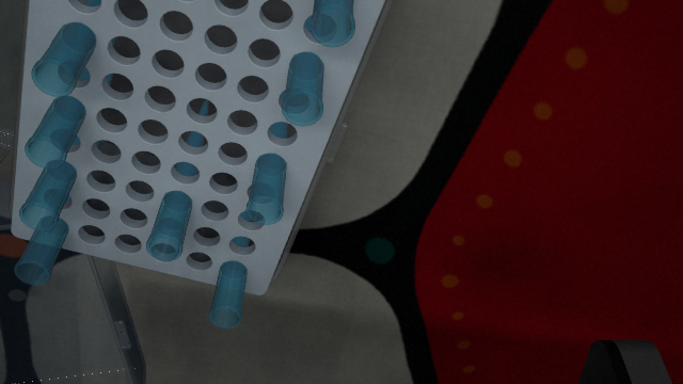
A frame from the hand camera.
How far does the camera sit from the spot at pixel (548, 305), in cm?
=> 31.7 centimetres.
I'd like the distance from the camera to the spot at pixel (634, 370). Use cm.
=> 9.2 centimetres.
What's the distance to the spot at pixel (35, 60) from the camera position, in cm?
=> 17.6 centimetres.
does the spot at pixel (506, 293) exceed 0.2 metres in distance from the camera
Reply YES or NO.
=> YES.
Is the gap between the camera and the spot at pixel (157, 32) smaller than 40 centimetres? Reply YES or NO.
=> YES.
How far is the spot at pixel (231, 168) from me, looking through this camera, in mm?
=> 196 millimetres.
